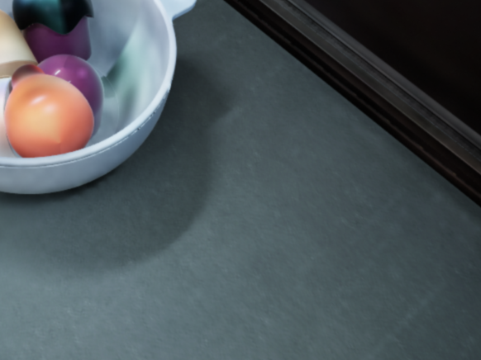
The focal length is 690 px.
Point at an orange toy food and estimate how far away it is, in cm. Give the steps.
Location: (52, 101)
Endpoints: (5, 111), (92, 111)
Size in pixels = 92 - 5 = 87 px
True size ~ 3.2 cm
Depth = focal length * true size / size in pixels = 690 * 3.2 / 87 = 25.4 cm
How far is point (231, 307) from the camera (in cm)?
29.5
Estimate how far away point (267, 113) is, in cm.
35.2
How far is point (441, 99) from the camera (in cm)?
35.9
